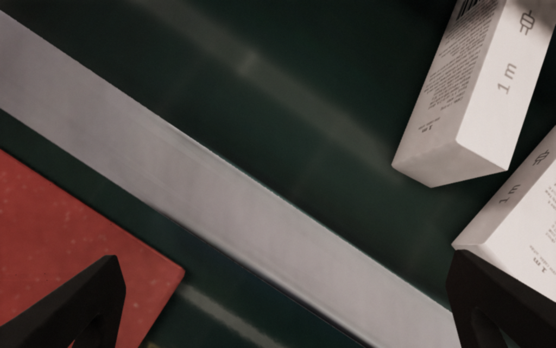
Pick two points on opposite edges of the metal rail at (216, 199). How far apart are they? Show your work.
Actual span ≈ 4.0 cm
Endpoints: (193, 234), (237, 168)
Span in the image = √((237 − 193)² + (234 − 168)²) = 79 px
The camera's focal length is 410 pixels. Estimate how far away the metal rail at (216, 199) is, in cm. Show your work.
Distance from the camera = focal length × actual span / span in the image = 410 × 4.0 / 79 = 20.8 cm
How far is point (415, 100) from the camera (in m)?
0.25
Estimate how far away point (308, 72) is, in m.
0.24
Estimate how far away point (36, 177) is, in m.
0.19
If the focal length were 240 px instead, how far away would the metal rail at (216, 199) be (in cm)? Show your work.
Distance from the camera = focal length × actual span / span in the image = 240 × 4.0 / 79 = 12.2 cm
